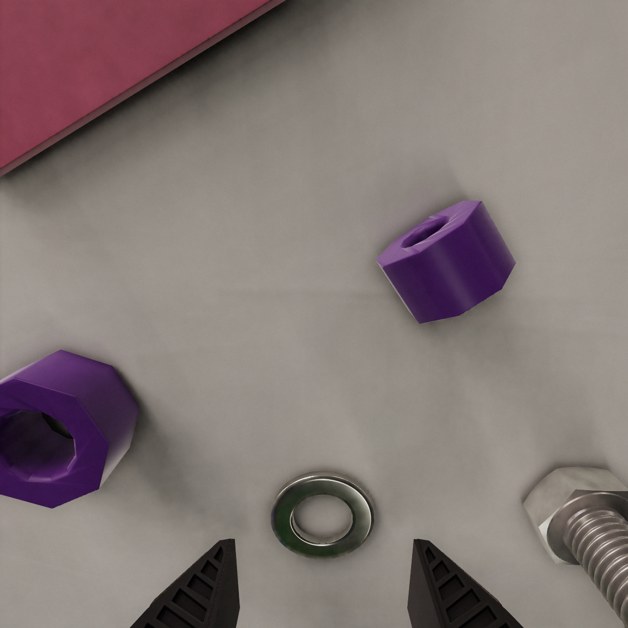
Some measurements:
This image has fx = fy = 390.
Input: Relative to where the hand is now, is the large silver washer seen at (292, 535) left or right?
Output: left
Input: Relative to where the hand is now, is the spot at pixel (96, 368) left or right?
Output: left
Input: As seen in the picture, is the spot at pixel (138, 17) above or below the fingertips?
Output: above
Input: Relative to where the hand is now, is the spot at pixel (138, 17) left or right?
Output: left
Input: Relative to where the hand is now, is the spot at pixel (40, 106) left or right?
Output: left
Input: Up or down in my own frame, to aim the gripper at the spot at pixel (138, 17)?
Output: up
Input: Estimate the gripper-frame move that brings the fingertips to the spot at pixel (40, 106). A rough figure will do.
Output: left 7 centimeters, up 13 centimeters, forward 1 centimeter
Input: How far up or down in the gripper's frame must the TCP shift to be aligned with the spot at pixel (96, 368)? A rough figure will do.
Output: up 6 centimeters
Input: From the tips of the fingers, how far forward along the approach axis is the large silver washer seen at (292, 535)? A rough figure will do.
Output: 2 centimeters
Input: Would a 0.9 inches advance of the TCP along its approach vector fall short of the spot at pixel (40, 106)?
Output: no
